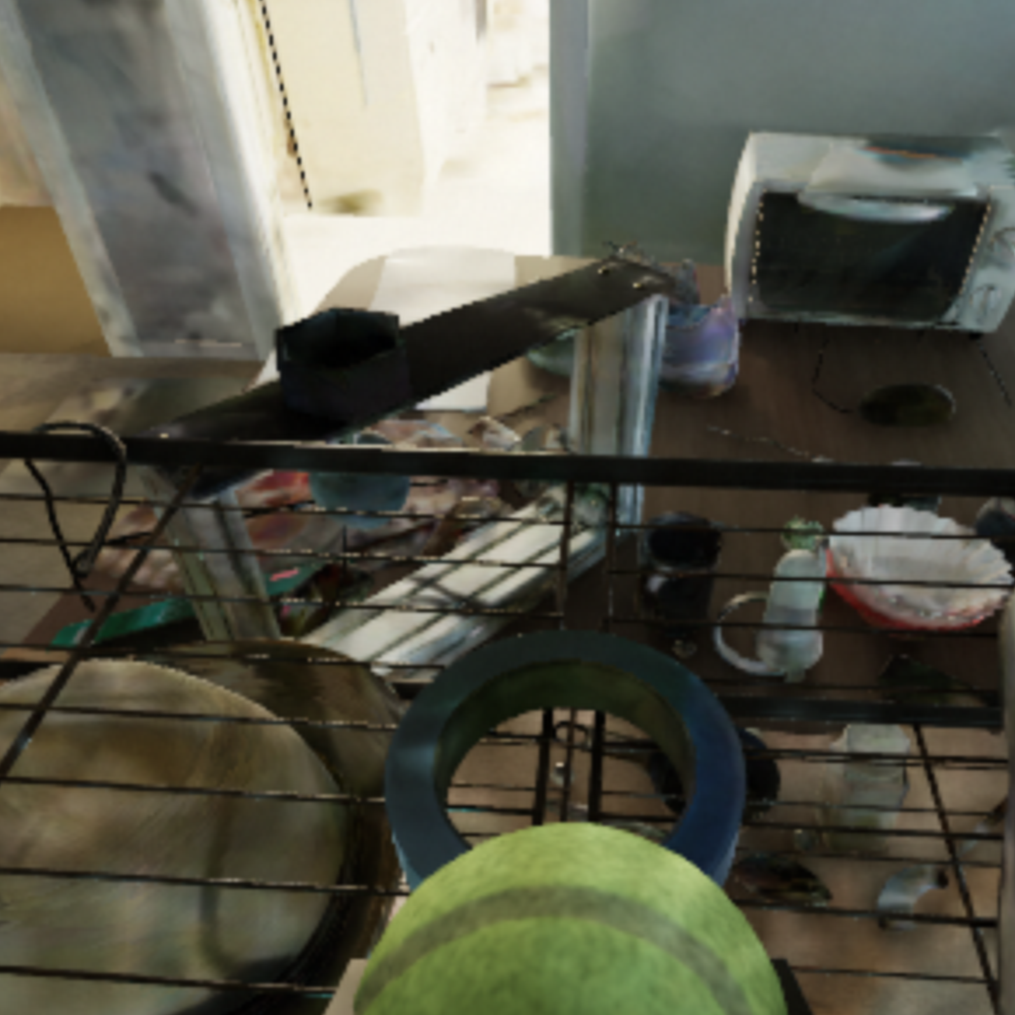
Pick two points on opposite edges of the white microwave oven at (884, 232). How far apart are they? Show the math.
True size ~ 27.4 cm
Edge pixels: (880, 324), (889, 133)
Size in pixels = sqrt((889 - 880)**2 + (324 - 133)**2) = 191 px
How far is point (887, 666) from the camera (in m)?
0.70
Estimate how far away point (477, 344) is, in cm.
60.2
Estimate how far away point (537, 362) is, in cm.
110.4
